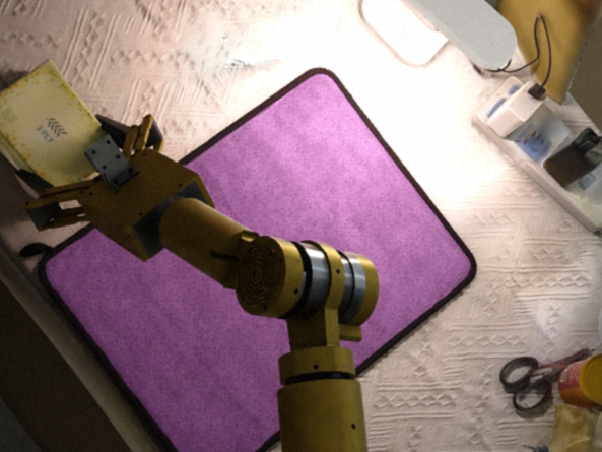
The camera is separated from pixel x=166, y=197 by 1.04 metres.
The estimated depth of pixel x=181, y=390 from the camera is 1.21 metres.
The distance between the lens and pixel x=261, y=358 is 1.24 metres.
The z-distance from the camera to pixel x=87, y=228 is 1.22 metres.
